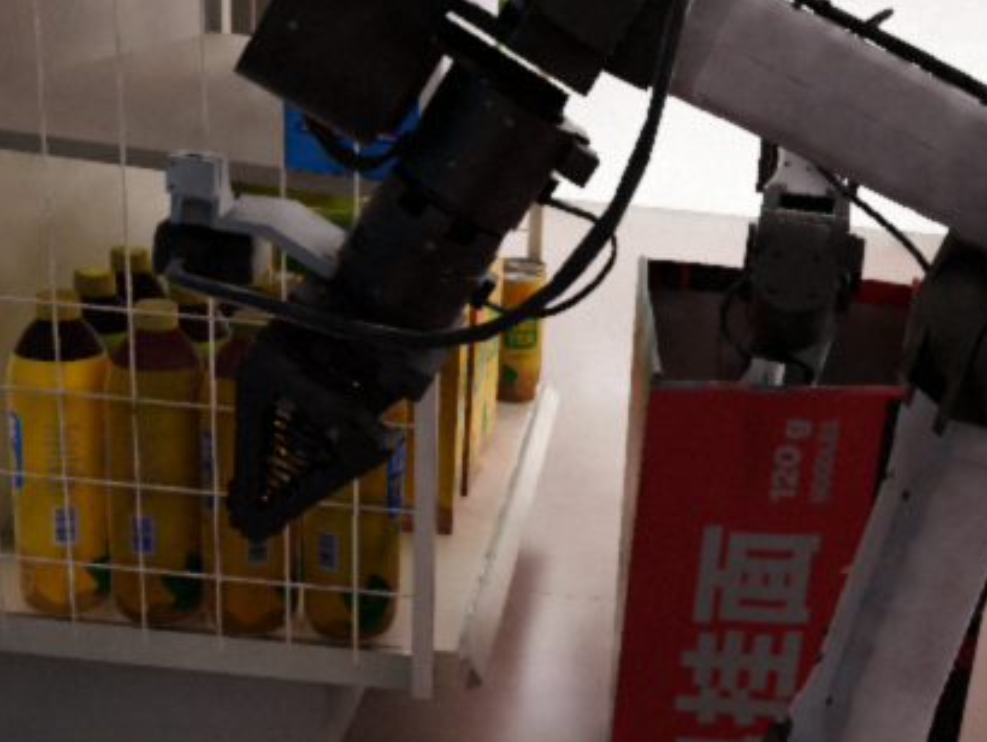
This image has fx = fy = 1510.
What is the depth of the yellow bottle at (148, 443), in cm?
105.9
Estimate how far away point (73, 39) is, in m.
1.343
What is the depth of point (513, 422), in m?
1.668
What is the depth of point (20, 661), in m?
1.180
